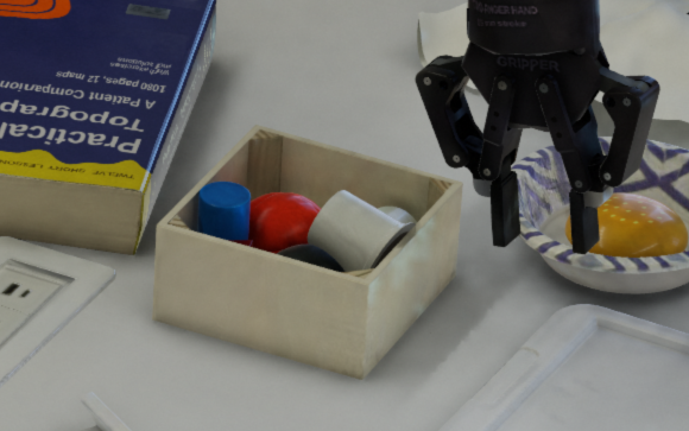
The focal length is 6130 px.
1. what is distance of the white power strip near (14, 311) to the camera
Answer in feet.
11.4 feet
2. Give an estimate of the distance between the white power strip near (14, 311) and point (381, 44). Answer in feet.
1.3 feet
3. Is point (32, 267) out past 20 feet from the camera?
no
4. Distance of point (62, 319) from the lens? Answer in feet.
11.4 feet
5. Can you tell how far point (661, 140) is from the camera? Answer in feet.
12.1 feet
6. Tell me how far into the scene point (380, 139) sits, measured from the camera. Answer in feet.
12.1 feet
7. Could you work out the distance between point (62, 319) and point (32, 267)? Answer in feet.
0.2 feet
